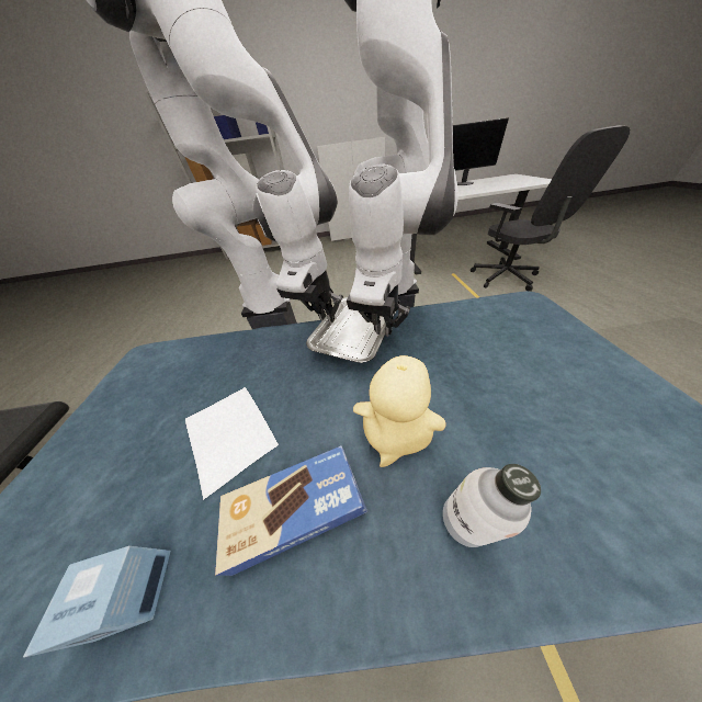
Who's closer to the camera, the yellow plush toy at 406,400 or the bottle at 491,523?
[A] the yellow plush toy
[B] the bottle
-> B
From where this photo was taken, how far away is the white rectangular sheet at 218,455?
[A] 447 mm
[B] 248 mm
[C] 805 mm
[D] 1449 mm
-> A
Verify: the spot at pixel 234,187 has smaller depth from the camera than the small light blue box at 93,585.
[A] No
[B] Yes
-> A
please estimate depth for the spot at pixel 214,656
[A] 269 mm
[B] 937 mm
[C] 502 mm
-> A
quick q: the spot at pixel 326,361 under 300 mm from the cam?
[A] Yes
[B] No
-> B
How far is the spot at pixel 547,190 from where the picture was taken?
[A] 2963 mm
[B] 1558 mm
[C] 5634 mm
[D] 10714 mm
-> B
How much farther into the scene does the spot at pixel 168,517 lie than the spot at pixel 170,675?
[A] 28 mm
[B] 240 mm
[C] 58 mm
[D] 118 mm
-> D
